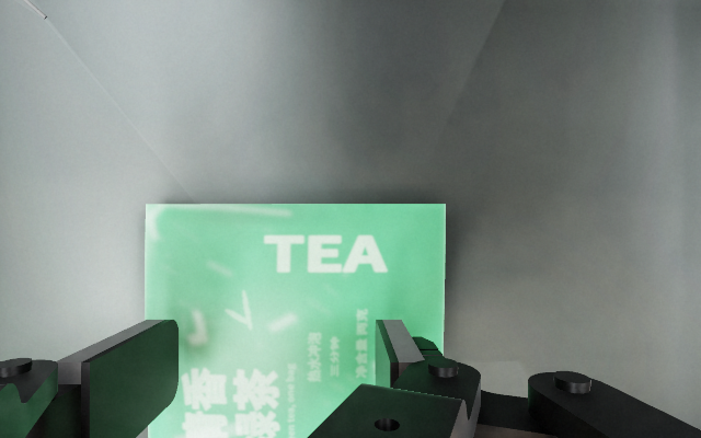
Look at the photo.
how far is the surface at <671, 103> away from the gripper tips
About 13.9 cm straight-line.
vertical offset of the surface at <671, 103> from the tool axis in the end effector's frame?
The TCP, moving up or down in the tool frame to center on the surface at <671, 103>, needs to go 7.3 cm up.
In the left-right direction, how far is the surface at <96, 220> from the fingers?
Looks like 6.1 cm left.
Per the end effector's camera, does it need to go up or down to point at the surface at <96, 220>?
Go up to aim at the surface at <96, 220>.
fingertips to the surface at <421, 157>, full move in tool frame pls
The surface at <421, 157> is 4.3 cm right, 5.7 cm up and 2.1 cm forward.
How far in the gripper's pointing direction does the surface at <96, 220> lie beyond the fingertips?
Something like 2.1 cm.
